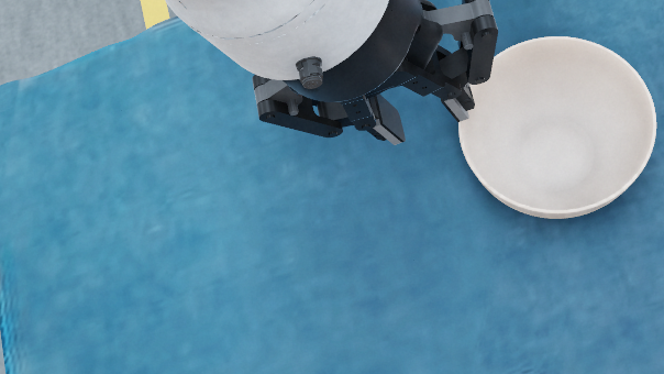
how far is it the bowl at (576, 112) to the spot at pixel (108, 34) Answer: Approximately 1104 mm
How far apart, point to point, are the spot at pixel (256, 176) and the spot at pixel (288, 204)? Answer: Approximately 32 mm
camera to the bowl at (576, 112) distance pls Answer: Approximately 644 mm
